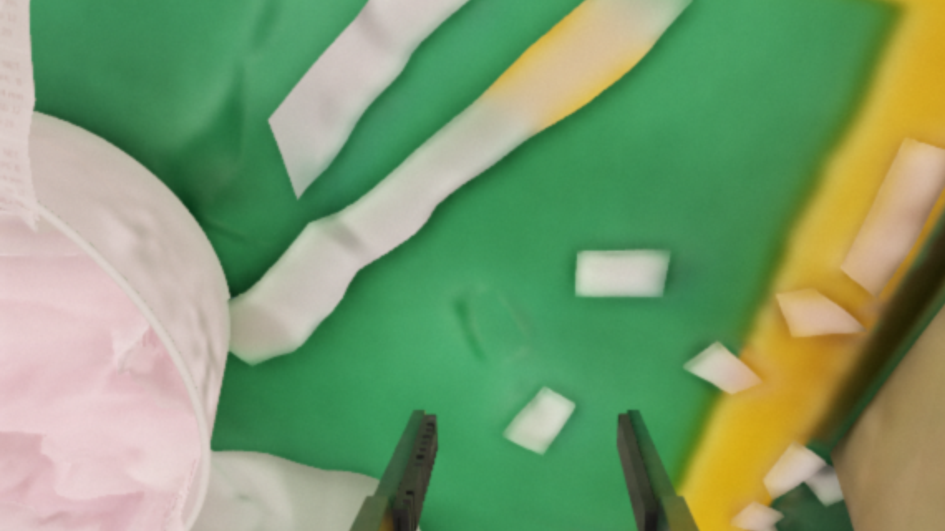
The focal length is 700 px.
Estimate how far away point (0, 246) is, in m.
0.190
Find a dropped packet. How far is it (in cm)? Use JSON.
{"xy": [647, 279], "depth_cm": 28.9}
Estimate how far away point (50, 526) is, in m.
0.271
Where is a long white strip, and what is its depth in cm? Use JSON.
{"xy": [269, 306], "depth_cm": 28.2}
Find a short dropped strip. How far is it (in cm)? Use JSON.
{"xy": [420, 5], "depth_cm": 23.4}
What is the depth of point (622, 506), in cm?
36.4
